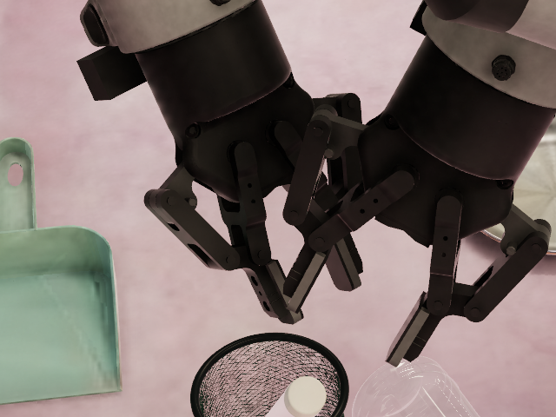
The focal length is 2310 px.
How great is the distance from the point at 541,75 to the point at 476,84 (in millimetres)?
32

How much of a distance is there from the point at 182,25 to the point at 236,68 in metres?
0.038

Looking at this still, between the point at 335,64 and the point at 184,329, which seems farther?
the point at 335,64

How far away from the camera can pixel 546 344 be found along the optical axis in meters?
1.430

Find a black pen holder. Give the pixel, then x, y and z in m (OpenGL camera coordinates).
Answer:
(321, 349), at (0.024, -0.080, -1.313)

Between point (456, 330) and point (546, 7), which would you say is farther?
point (456, 330)

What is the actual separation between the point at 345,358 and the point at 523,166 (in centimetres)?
32.8

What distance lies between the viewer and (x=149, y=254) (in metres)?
1.517

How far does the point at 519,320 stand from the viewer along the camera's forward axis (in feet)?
4.745

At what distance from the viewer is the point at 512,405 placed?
1.396 metres

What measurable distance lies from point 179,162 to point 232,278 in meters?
0.250

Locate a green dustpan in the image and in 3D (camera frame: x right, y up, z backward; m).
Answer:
(13, 276), at (-0.173, -0.045, -1.507)

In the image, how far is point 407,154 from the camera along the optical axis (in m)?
1.149

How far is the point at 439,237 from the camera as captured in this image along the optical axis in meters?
1.155

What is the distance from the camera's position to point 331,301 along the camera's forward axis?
4.830 ft

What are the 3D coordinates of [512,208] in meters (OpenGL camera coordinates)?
(0.118, 0.000, -1.160)

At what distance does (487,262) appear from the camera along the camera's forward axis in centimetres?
148.5

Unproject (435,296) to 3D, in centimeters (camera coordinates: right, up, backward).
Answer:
(8.0, -4.5, -117.3)

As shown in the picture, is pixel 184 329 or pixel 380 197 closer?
pixel 380 197
